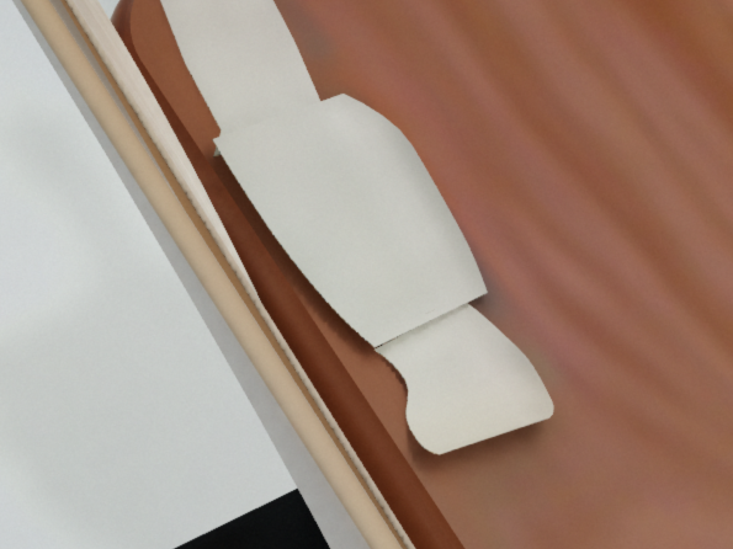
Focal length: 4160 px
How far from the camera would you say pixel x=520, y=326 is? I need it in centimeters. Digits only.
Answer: 72.8
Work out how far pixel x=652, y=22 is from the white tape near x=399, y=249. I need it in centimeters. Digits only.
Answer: 7.0
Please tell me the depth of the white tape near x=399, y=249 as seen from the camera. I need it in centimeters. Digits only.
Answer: 73.1
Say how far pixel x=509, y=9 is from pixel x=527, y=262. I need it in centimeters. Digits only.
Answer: 5.5
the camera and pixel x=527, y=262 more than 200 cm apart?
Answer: No
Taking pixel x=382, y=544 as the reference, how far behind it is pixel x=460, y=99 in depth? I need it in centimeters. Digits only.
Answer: 22.3
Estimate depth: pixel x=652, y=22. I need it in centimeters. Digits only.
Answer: 76.3
